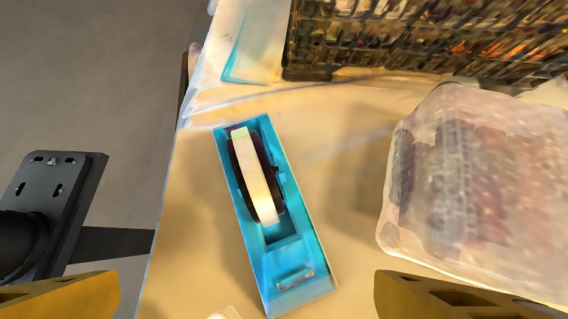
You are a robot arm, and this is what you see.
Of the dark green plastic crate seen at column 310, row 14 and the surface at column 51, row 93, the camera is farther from the surface at column 51, row 93.
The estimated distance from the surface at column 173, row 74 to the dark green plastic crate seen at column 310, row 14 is 1.239 m.
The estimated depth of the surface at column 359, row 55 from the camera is 0.271 m.
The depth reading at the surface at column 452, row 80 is 0.272 m.
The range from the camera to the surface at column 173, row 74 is 1.179 m.
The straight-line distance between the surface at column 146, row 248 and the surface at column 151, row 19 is 1.642 m.
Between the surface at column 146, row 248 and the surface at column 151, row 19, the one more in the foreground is the surface at column 146, row 248.
